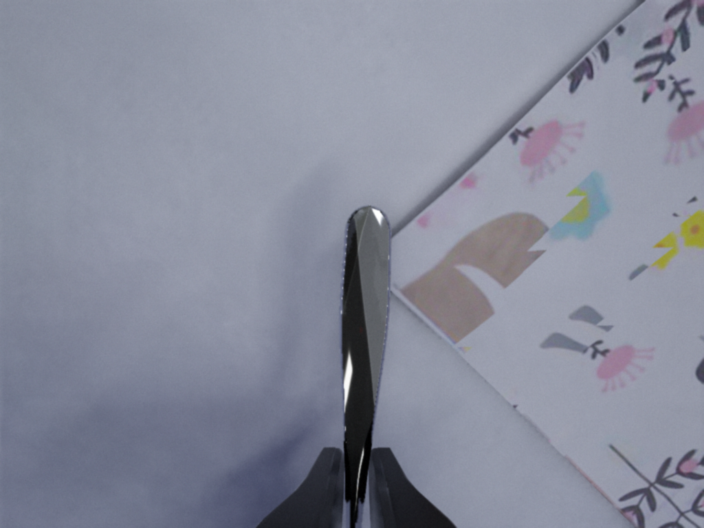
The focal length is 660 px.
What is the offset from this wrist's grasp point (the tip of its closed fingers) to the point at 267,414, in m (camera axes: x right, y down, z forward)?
(-0.035, -0.012, 0.053)

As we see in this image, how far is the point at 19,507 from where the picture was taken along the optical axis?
273 mm

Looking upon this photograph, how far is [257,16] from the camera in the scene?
0.676 feet

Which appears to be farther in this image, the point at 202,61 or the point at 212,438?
the point at 212,438

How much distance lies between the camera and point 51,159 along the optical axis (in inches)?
8.67

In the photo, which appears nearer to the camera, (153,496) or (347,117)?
(347,117)

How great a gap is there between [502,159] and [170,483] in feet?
0.60

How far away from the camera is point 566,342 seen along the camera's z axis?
0.832 feet

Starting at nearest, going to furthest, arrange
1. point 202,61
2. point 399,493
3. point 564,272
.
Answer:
point 399,493, point 202,61, point 564,272

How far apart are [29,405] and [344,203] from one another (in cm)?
14.5

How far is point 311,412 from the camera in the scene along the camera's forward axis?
262 mm

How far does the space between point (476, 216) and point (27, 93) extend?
0.15 metres

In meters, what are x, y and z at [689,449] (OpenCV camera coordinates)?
(0.140, 0.076, 0.274)

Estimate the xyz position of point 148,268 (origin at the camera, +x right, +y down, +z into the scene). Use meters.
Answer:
(-0.072, 0.002, 0.236)

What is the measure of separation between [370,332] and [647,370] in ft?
0.44

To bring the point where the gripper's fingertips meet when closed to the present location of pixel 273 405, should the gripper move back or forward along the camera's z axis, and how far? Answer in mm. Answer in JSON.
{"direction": "forward", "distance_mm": 52}

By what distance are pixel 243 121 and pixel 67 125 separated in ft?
0.19

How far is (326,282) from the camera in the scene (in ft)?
0.79

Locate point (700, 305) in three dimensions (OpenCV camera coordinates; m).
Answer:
(0.131, 0.016, 0.250)

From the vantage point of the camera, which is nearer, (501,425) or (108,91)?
(108,91)

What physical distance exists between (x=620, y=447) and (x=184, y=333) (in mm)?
181

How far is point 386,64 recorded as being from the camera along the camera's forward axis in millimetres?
213

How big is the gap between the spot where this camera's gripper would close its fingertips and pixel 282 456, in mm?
68

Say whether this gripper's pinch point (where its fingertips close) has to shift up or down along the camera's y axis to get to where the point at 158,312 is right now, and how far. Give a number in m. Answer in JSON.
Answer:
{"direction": "up", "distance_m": 0.054}

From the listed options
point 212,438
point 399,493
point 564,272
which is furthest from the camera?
point 212,438

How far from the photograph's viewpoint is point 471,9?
0.21 m

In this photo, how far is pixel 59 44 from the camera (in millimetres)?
207
